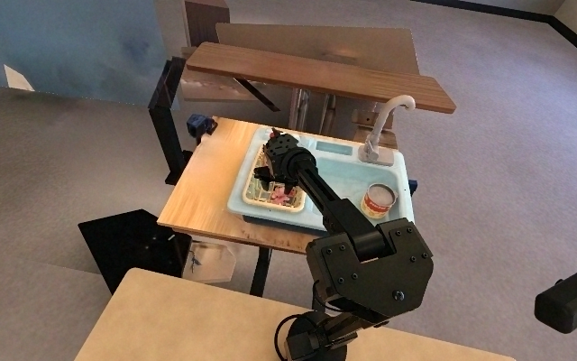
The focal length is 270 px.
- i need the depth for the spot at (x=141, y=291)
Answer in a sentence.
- The spot at (x=141, y=291) appears at a camera distance of 54 centimeters.
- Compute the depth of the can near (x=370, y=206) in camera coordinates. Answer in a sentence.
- In camera coordinates, the can near (x=370, y=206) has a depth of 61 centimeters.
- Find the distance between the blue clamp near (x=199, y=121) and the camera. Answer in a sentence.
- From the look of it, the blue clamp near (x=199, y=121) is 73 centimeters from the camera.
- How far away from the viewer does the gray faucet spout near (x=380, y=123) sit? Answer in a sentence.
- The distance between the lens and the gray faucet spout near (x=380, y=123) is 61 centimeters.
